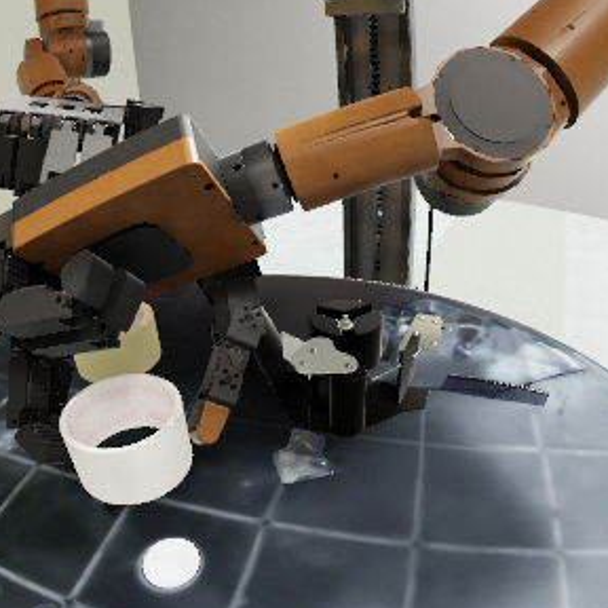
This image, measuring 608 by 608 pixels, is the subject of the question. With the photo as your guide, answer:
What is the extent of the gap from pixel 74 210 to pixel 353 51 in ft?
2.486

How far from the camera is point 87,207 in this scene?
0.222 meters

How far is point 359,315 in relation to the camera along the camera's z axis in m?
0.478

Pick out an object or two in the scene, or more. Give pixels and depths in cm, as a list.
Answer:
- white tape roll (150, 402): 33.9 cm
- white disc (167, 558): 27.1 cm
- clear plastic scrap (307, 446): 35.8 cm

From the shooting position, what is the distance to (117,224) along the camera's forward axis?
242 mm

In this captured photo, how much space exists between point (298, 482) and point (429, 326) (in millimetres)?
171

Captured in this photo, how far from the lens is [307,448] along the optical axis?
1.167 feet

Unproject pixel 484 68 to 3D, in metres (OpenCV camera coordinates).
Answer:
(0.108, -0.139, 0.250)

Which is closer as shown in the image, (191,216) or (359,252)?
(191,216)

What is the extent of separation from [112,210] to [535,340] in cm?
44.2

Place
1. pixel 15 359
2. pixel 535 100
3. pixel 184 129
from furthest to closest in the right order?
pixel 15 359 → pixel 535 100 → pixel 184 129

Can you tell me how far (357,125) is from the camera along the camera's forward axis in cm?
24.5

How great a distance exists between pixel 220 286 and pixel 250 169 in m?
0.113

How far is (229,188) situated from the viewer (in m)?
0.256

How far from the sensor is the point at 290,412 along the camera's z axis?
40.5cm

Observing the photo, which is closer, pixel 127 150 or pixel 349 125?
pixel 127 150

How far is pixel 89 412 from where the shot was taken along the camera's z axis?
32.0cm

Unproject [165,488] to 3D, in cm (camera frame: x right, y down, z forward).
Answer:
(-8.9, 12.0, 28.9)
